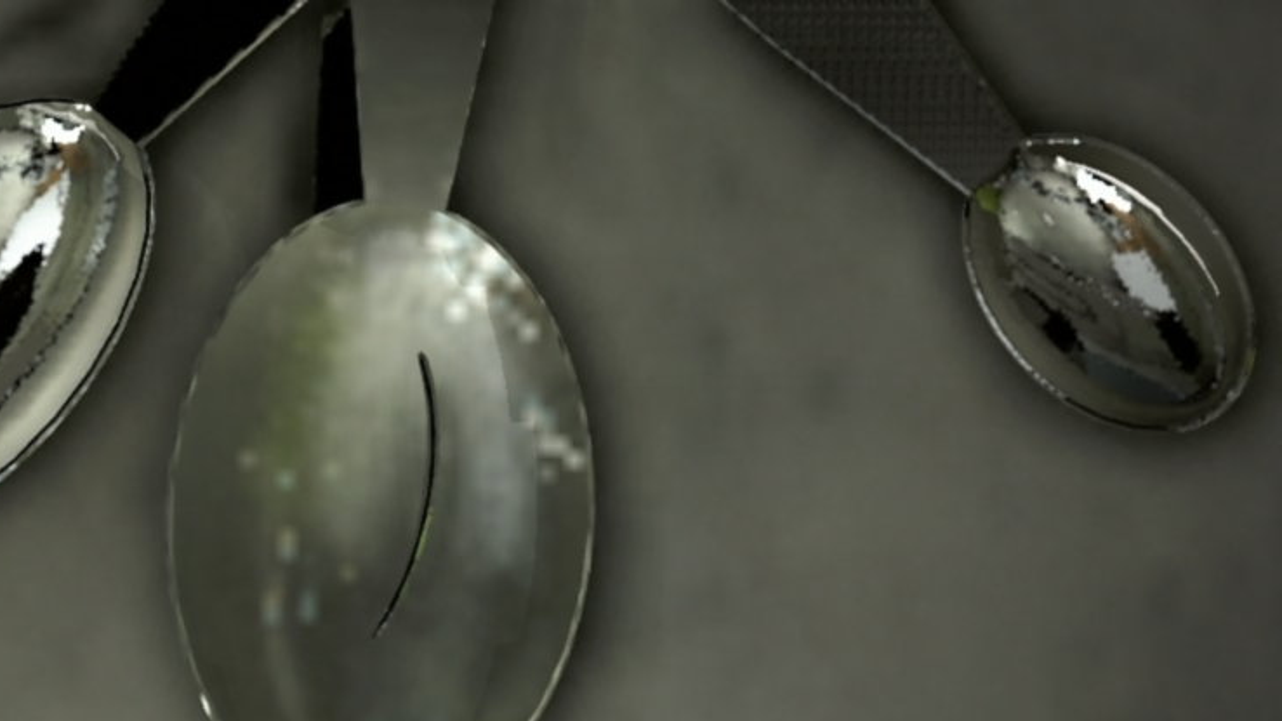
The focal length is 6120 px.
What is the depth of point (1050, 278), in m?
0.496
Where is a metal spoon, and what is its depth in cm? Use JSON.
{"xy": [422, 466], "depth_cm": 50.4}
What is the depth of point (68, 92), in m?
0.530
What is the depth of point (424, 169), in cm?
50.0
